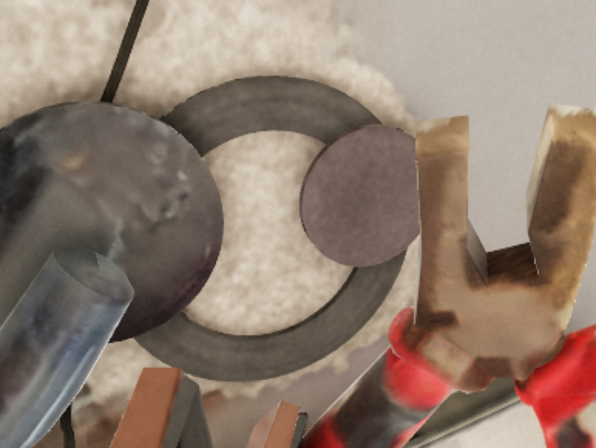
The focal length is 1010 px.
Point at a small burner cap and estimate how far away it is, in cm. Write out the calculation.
Location: (366, 212)
Edges: (354, 128), (362, 266)
Size in pixels = √((362 − 354)² + (266 − 128)²) = 138 px
Physical size ≈ 5.7 cm
Distance = focal length × physical size / size in pixels = 1010 × 5.7 / 138 = 41.7 cm
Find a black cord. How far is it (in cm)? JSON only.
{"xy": [64, 427], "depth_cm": 36.8}
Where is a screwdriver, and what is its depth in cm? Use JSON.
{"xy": [59, 337], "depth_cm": 32.9}
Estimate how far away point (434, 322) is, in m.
0.195
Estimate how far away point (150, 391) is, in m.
0.109
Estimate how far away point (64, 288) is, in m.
0.326
